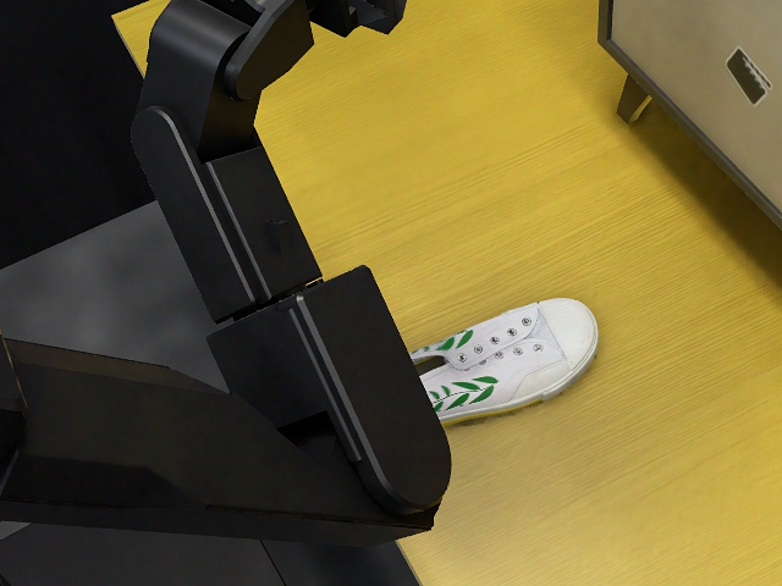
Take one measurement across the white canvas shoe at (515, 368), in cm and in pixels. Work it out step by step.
Actual size ~ 9.0 cm
Endpoints: (494, 317), (530, 403)
Size in pixels = sqrt((530 - 494)**2 + (403 - 317)**2) = 93 px
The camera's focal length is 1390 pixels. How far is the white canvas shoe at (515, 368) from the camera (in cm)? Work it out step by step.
Depth = focal length * actual size / size in pixels = 1390 * 9.0 / 93 = 134.5 cm
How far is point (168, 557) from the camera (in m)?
1.802
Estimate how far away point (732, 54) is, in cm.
118.7
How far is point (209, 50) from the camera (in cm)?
89.5
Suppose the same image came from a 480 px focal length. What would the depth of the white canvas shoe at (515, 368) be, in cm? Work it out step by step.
Depth = focal length * actual size / size in pixels = 480 * 9.0 / 93 = 46.5 cm
